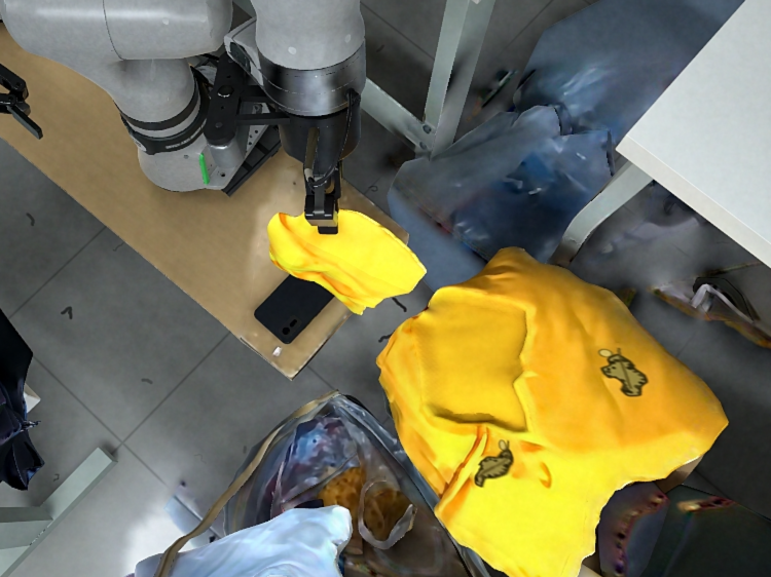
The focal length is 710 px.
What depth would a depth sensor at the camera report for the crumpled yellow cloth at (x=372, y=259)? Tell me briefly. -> Its depth is about 78.4 cm.
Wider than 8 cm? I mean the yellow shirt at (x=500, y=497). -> Yes
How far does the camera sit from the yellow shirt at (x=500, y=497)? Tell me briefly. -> Its depth is about 97.5 cm.
